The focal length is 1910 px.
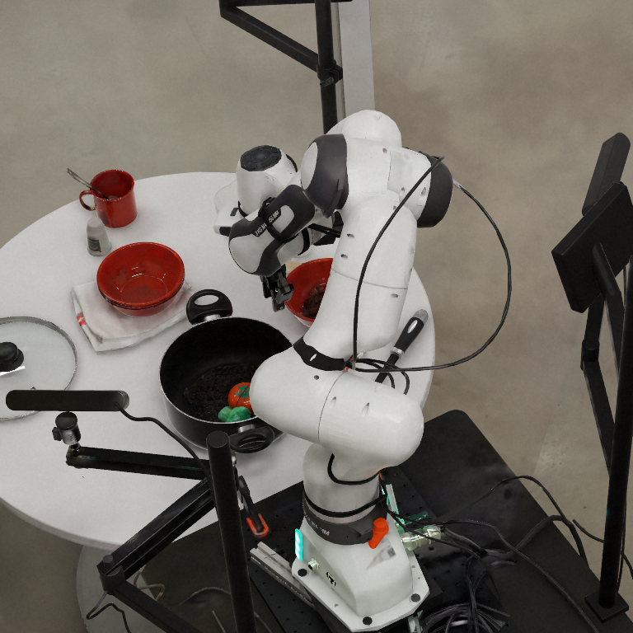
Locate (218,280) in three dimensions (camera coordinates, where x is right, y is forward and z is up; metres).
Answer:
(-0.185, 3.587, 0.067)

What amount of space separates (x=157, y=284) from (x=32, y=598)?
2.756 ft

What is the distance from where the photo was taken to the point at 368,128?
8.973 ft

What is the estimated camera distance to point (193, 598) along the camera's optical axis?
294.4 centimetres

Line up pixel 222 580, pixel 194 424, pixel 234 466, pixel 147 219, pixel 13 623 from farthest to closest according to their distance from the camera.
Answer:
pixel 13 623, pixel 147 219, pixel 194 424, pixel 222 580, pixel 234 466

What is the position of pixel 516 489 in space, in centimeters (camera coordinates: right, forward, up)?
(31.9, 304.8, -27.7)

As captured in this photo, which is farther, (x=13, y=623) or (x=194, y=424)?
(x=13, y=623)

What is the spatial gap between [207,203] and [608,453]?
129.2cm

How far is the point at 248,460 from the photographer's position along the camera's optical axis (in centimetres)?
329.4

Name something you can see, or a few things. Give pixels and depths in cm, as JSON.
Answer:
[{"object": "shaker", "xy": [96, 241], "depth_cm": 362.2}, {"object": "black cooking pot", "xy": [215, 351], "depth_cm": 343.0}, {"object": "red bowl", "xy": [129, 267], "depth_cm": 358.0}, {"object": "black spoon", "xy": [403, 343], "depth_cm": 341.7}, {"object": "red mug", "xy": [110, 211], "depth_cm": 366.2}]

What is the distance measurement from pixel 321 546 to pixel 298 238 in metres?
0.507

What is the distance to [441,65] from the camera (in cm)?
507.5

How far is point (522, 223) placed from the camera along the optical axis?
4660mm

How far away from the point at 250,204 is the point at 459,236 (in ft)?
5.318

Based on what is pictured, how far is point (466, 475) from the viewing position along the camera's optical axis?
3072 mm

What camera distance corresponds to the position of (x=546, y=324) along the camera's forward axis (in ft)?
14.552

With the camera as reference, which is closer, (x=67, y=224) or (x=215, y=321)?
(x=215, y=321)

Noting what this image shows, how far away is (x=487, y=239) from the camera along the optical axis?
4632mm
